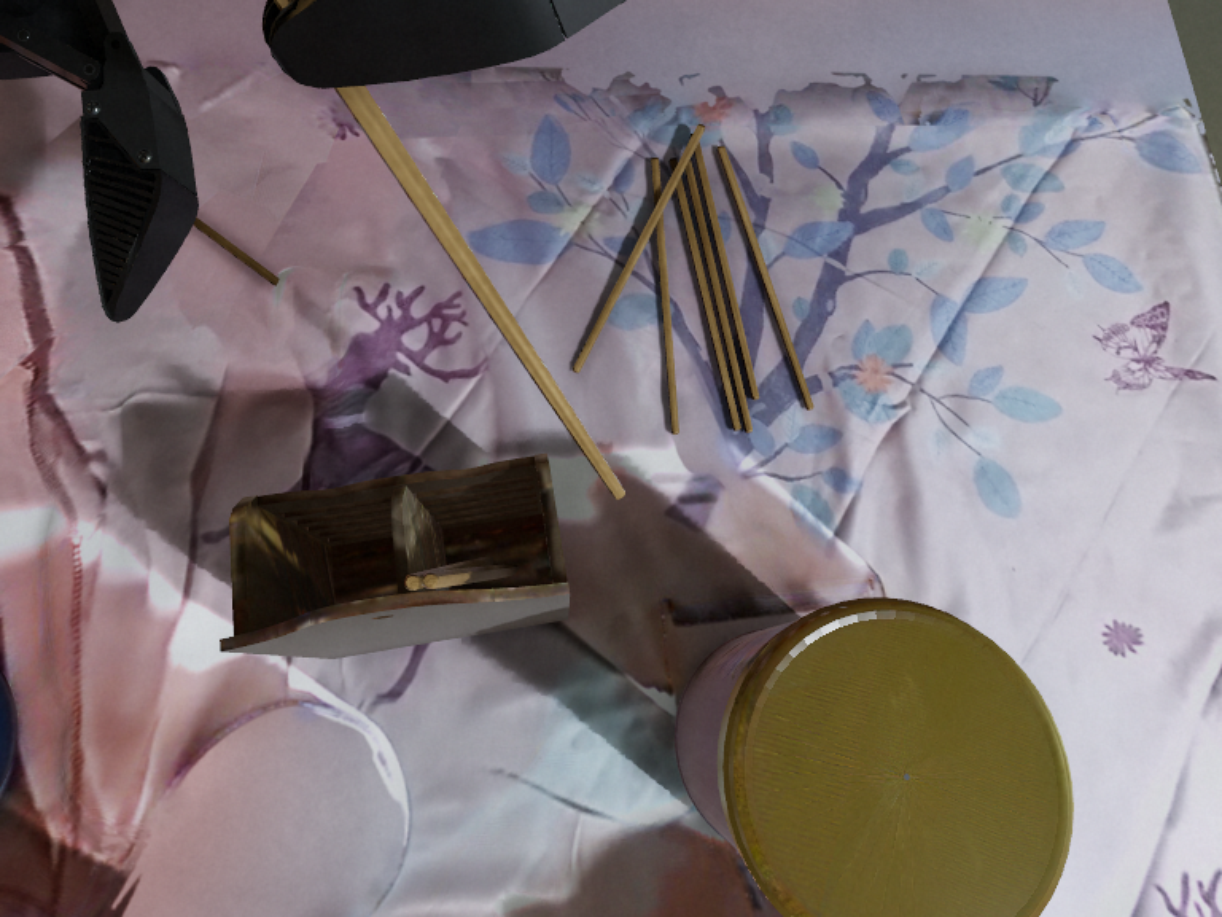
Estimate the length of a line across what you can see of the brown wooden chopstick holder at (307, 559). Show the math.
Actual span ~ 13.9 cm
Opposite edges: (232, 586), (561, 538)
Span in pixels = sqrt((561 - 232)**2 + (586 - 538)**2) = 332 px
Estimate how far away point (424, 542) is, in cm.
37.9
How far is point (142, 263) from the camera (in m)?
0.274
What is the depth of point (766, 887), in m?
0.272
